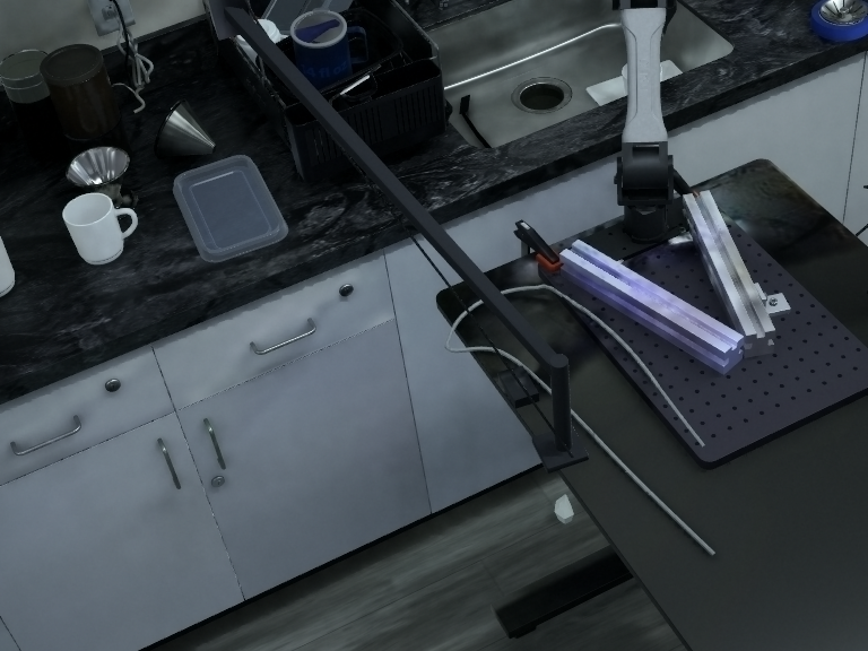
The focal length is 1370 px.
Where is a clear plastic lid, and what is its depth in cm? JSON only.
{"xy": [223, 209], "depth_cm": 226.4}
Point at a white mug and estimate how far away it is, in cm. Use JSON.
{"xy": [103, 245], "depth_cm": 217.0}
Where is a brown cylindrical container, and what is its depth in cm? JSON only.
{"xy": [97, 104], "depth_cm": 226.1}
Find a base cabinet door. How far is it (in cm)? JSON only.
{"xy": [272, 477], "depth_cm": 244.9}
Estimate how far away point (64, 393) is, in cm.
211.5
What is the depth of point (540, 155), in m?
2.27
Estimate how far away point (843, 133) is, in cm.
257.4
